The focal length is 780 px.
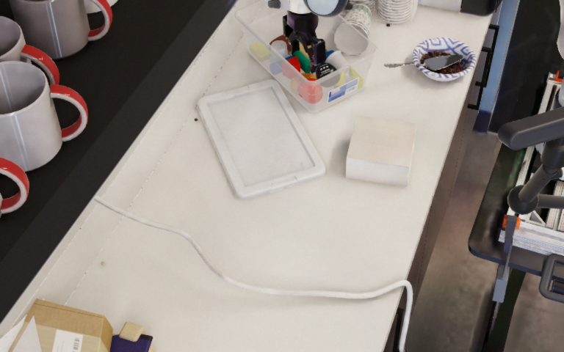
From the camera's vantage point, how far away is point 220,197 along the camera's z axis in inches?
65.20

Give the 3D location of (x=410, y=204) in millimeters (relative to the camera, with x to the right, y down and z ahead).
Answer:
(266, 59, 1628)

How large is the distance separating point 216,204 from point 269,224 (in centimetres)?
12.6

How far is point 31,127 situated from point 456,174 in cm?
200.6

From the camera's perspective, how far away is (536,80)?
188.3cm

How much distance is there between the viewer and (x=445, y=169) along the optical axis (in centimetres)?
208.2

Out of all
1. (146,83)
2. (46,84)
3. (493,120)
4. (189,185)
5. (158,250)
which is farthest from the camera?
(493,120)

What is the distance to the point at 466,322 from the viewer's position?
2418 mm

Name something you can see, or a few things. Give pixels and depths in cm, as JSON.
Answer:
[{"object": "white translucent bin lid", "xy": [249, 154], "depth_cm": 172.7}, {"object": "mug", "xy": [6, 170], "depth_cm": 71.8}, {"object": "white power cable", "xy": [350, 294], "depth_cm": 146.2}]

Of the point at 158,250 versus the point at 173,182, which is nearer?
the point at 158,250

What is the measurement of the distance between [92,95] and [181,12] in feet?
0.583

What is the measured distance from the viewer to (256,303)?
147.8cm

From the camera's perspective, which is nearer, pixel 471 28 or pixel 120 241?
pixel 120 241

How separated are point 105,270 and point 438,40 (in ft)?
3.211

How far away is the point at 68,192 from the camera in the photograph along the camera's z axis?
0.810 meters

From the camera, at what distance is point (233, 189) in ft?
5.475

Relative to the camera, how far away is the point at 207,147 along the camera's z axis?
5.765ft

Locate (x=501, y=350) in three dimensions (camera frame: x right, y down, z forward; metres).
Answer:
(0.625, 0.498, 2.225)
